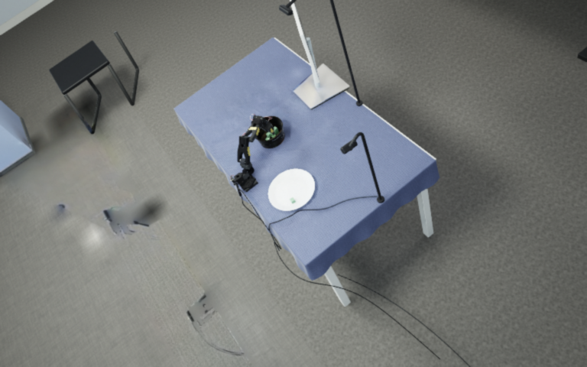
The width of the white plate at column 296, row 183 is about 0.24 m.
As far as I can tell, the white plate at column 296, row 183 is 2.50 m from the camera.
